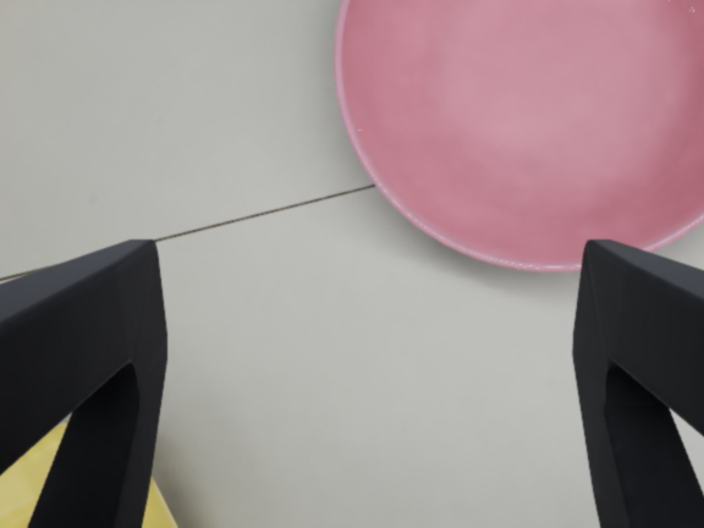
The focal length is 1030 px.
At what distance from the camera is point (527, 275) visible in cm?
34.5

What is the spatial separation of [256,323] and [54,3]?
14.8 cm

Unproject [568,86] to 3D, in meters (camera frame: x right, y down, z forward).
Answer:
(0.073, -0.060, 0.345)

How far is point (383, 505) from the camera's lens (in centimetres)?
35.0

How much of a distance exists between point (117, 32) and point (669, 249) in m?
0.215

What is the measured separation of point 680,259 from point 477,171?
0.238 ft

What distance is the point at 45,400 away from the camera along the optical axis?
0.239 ft

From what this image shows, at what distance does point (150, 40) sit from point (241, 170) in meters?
0.062

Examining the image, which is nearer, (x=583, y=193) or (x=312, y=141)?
(x=583, y=193)

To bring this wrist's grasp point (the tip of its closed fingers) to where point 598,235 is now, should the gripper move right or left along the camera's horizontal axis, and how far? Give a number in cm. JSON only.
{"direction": "right", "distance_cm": 7.6}

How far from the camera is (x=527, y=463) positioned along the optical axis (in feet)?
1.116

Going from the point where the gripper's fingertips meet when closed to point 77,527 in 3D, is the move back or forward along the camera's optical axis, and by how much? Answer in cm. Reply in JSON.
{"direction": "back", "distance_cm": 2.0}

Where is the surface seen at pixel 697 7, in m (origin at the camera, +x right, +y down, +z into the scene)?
(0.111, -0.082, 0.330)

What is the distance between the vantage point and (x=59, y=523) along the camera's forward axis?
0.090 meters

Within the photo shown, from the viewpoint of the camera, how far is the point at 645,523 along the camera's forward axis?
0.090m

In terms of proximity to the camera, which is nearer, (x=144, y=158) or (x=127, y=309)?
(x=127, y=309)

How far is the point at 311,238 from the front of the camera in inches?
14.32

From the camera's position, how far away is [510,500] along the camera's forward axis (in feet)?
1.117

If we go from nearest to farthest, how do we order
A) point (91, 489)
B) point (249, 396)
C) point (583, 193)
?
point (91, 489)
point (583, 193)
point (249, 396)

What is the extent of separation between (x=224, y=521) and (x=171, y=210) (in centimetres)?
11.3

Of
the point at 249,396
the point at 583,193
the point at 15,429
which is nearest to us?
the point at 15,429

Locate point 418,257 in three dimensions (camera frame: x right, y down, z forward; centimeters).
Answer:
(2.3, -0.2, 35.4)

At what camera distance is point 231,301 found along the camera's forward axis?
368 mm

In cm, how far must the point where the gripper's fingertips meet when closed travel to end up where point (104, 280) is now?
3.3

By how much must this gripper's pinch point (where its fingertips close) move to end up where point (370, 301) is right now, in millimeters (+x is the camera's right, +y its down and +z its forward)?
(5, 10, 247)

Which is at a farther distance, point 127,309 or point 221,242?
point 221,242
